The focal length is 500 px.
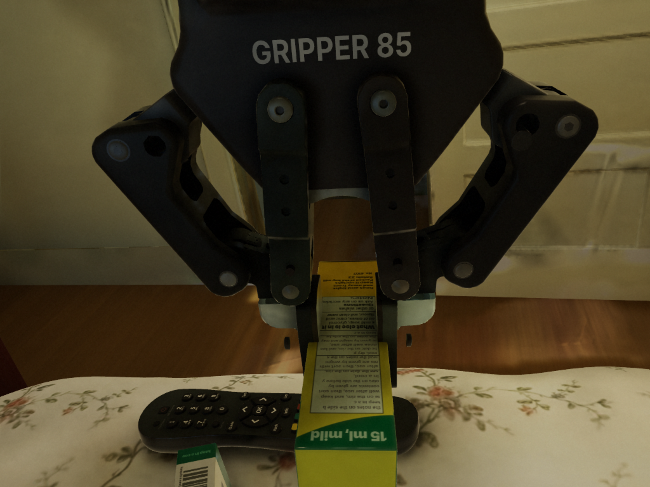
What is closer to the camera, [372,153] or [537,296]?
[372,153]

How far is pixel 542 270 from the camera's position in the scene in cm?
162.1

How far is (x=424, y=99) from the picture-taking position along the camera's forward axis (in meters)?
0.125

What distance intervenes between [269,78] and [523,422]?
0.291 meters

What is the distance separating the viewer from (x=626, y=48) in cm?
127.0

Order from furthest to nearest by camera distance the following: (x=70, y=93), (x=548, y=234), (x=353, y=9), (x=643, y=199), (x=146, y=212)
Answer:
(x=70, y=93) → (x=548, y=234) → (x=643, y=199) → (x=146, y=212) → (x=353, y=9)

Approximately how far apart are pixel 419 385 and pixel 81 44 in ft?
5.792

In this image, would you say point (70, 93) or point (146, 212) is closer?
point (146, 212)

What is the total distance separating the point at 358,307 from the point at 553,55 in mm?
1381

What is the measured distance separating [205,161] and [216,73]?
1.722 metres

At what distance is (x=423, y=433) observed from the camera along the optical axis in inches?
12.86

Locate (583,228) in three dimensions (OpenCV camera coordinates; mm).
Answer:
(788, -46, 1528)

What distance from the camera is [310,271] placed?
0.150 m

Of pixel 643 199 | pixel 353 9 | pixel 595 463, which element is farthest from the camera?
pixel 643 199

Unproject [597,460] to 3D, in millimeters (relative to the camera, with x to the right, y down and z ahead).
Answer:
(159, 126, 291)

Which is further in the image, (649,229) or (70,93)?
(70,93)

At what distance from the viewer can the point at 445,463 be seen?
30.6 centimetres

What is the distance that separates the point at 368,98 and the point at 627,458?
284mm

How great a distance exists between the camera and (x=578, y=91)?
52.97 inches

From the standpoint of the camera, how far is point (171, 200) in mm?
140

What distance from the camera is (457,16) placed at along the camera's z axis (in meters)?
0.117

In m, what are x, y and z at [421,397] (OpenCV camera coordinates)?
(0.069, 0.110, 0.357)

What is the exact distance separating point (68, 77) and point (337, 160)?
1937 millimetres
